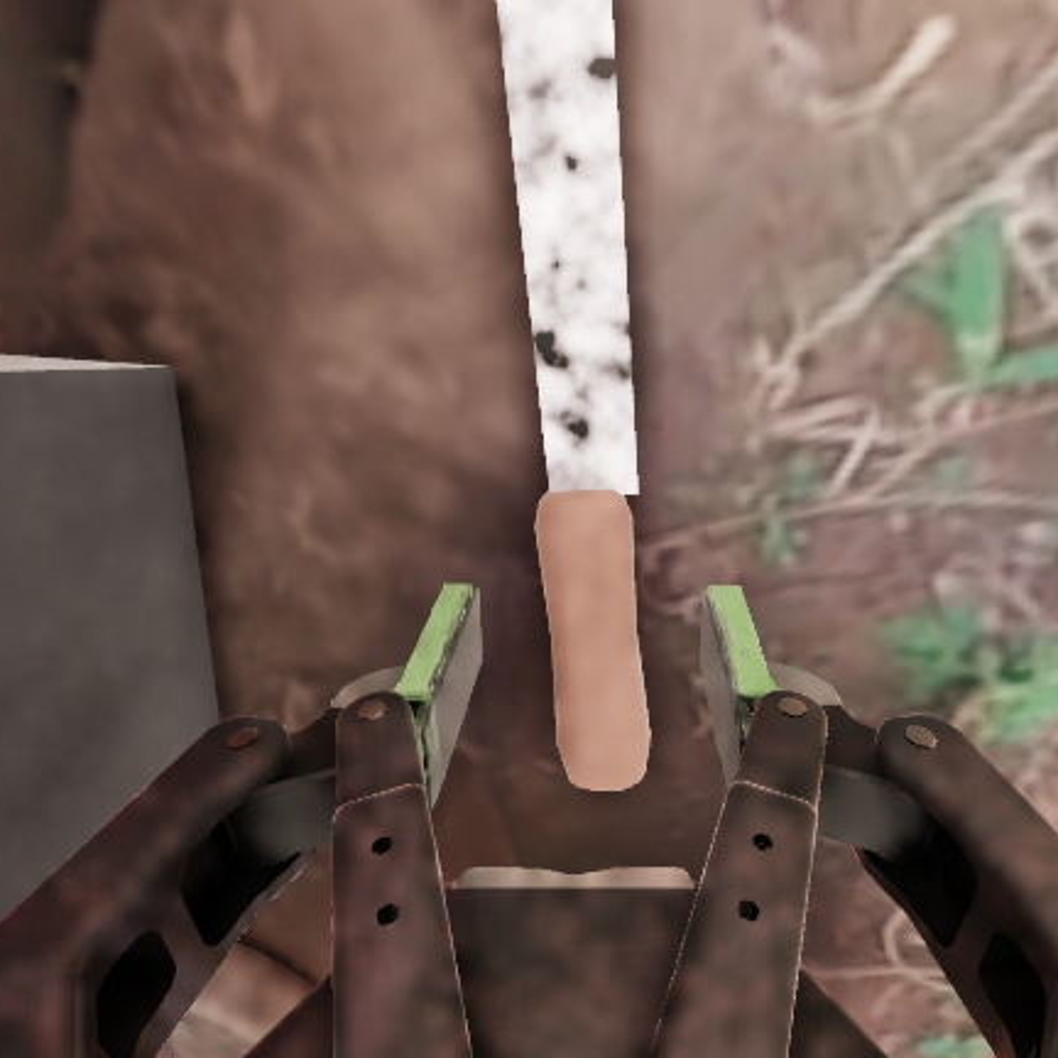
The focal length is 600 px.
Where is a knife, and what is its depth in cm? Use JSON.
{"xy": [598, 459], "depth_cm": 15.4}
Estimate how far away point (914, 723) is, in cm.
9.6
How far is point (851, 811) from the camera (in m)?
0.097
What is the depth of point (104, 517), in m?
0.147
